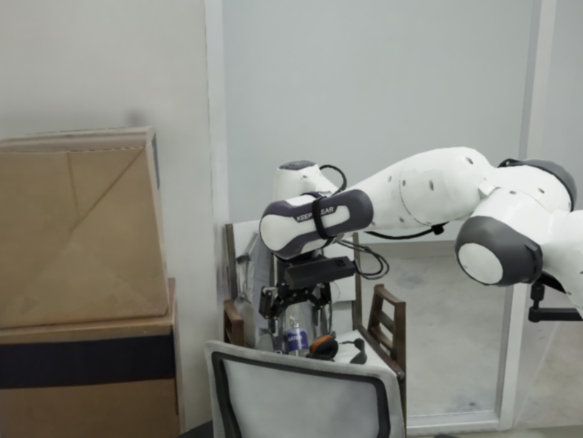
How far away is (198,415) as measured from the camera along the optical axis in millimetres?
2968

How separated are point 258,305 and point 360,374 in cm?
104.7

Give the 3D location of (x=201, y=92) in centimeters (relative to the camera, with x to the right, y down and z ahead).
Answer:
(-28.6, -40.0, 255.0)

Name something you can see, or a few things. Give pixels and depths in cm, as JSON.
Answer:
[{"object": "cardboard box", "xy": [80, 194], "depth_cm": 225.2}]

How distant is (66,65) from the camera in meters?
2.484

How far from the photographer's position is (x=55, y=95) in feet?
8.242

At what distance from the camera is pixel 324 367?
5.151 ft

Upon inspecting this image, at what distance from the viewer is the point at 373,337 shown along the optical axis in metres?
2.698

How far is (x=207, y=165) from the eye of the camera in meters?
2.634

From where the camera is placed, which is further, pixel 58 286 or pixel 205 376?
pixel 205 376

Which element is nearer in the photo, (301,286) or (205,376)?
(301,286)

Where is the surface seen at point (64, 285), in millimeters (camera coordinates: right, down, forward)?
(-659, 195, 2337)

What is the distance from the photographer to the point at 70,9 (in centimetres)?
242.8

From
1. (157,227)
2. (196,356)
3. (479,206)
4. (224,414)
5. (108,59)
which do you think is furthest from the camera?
(196,356)

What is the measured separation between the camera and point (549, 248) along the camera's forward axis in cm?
103.2

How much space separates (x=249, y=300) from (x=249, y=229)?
0.884 feet

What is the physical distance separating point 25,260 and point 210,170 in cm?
66.2

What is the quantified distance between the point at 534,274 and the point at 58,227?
62.06 inches
